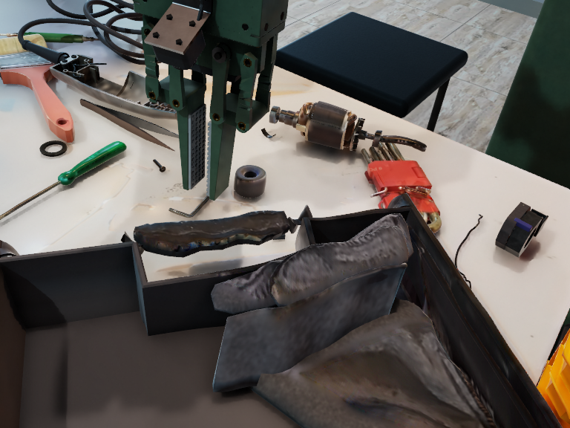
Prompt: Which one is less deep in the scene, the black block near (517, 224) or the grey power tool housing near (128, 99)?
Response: black block

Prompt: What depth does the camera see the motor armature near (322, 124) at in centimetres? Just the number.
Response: 51.6

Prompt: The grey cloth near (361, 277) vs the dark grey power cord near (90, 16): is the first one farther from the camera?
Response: No.

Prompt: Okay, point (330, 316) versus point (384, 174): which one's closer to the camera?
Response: point (330, 316)

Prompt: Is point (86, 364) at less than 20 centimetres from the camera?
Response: No.

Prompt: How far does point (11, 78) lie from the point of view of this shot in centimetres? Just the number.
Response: 57.0

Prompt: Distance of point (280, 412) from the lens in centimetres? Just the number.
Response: 32.4

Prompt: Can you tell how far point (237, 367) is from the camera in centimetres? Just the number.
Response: 32.4

